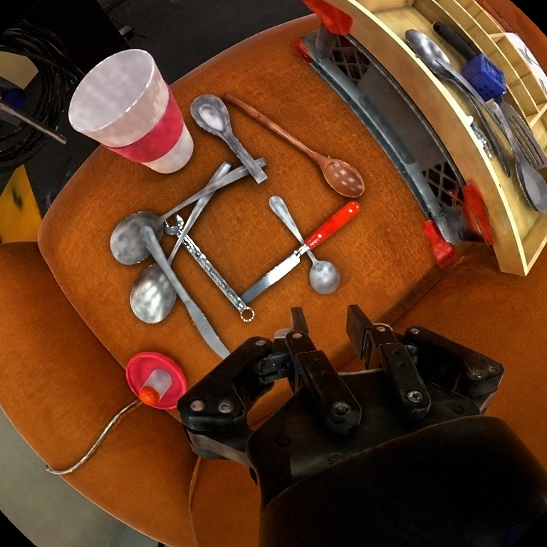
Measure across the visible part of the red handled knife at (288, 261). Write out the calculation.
True span ≈ 19.3 cm
Edge pixels: (242, 301), (358, 203)
Span in pixels = √((358 - 242)² + (301 - 203)²) = 152 px
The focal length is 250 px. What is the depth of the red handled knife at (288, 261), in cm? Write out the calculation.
Depth = focal length · true span / span in pixels = 250 · 19.3 / 152 = 31.7 cm
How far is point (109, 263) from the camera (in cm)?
30.3
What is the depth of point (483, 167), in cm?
16.7
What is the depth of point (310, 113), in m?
0.292
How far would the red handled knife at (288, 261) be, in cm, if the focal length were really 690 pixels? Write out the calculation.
Depth = focal length · true span / span in pixels = 690 · 19.3 / 152 = 87.6 cm
